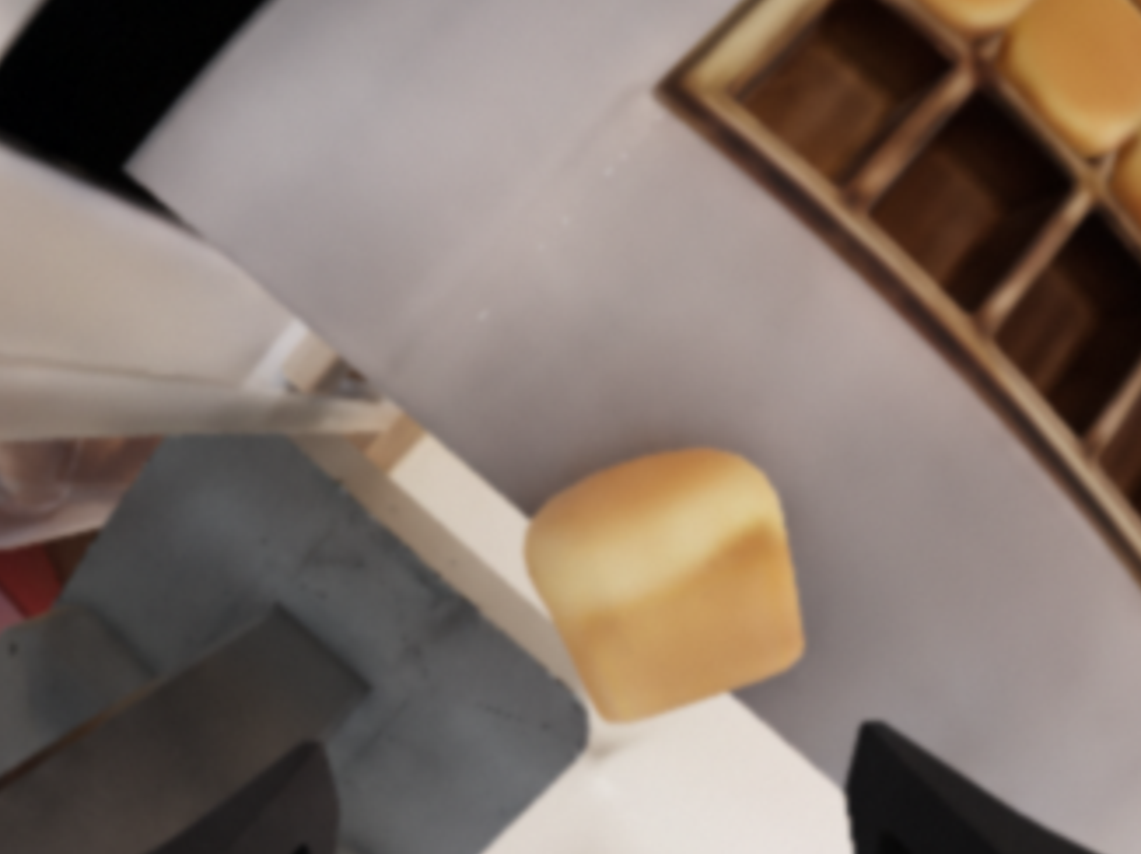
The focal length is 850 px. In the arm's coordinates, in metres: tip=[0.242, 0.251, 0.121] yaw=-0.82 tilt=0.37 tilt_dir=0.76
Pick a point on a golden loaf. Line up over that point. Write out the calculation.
Golden loaf: at (680, 575)
Where the gripper would land: (587, 653)
Offset right in the image ≈ 0.019 m
Offset up in the image ≈ 0.017 m
Image right, in the arm's axes = (cos(yaw), sin(yaw)) = (cos(-0.82), sin(-0.82)) = (0.682, -0.731)
Image up, in the arm's axes = (-sin(yaw), cos(yaw)) = (0.731, 0.682)
Move = offset right * image right + offset up * image up = 0.019 * (0.682, -0.731) + 0.017 * (0.731, 0.682) = (0.025, -0.002) m
Target = tip + move = (0.242, 0.251) + (0.025, -0.002) = (0.267, 0.249) m
Distance to move = sqrt(0.025^2 + (-0.002)^2) = 0.025 m
Lined up to begin with (within 0.02 m)? 0.025 >= 0.02, so no
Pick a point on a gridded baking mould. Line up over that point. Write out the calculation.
Gridded baking mould: at (869, 120)
Where the gripper would land: (587, 653)
Offset right in the image ≈ 0.091 m
Offset up in the image ≈ 0.144 m
Image right, in the arm's axes = (cos(yaw), sin(yaw)) = (cos(-0.82), sin(-0.82)) = (0.682, -0.731)
Image up, in the arm's axes = (-sin(yaw), cos(yaw)) = (0.731, 0.682)
Move = offset right * image right + offset up * image up = 0.091 * (0.682, -0.731) + 0.144 * (0.731, 0.682) = (0.167, 0.032) m
Target = tip + move = (0.242, 0.251) + (0.167, 0.032) = (0.409, 0.283) m
Distance to move = sqrt(0.167^2 + 0.032^2) = 0.170 m
Lined up to begin with (within 0.02 m)? 0.170 >= 0.02, so no
